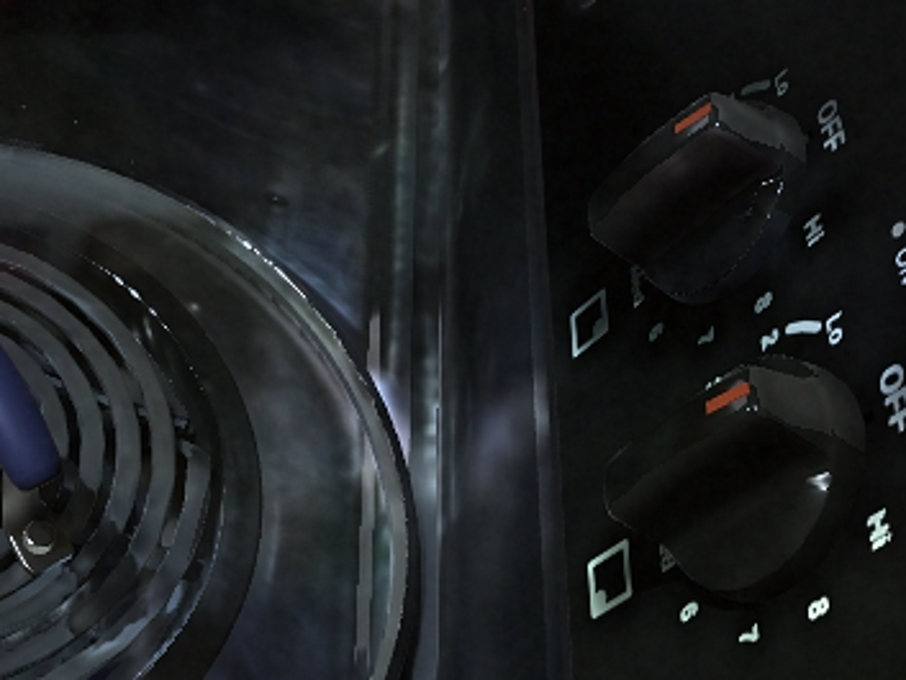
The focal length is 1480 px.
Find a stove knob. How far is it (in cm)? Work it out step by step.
Position in the image: (689, 216)
Edge pixels: (644, 273), (772, 107)
Apparent size = √((772 - 644)² + (273 - 107)²) = 210 px
Real size ≈ 4.9 cm
Depth = focal length · real size / apparent size = 1480 · 4.9 / 210 = 34.5 cm
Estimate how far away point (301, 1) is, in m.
0.694
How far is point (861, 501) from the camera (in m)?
0.276
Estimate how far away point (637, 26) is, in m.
0.415
